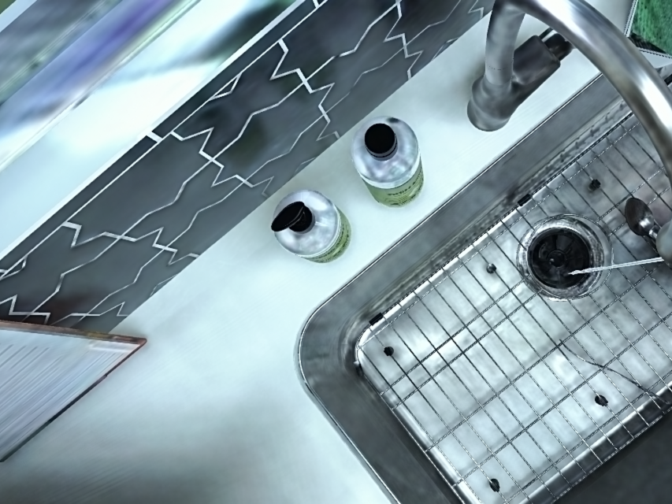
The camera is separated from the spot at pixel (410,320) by 106.7 cm.
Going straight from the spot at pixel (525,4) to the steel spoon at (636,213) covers 59.4 cm.
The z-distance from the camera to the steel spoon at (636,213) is 100.4 cm.
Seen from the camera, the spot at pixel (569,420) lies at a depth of 102.2 cm.
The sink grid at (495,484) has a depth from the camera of 100.4 cm.
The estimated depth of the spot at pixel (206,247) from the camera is 86.2 cm.
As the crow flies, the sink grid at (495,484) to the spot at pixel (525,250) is 32.5 cm.
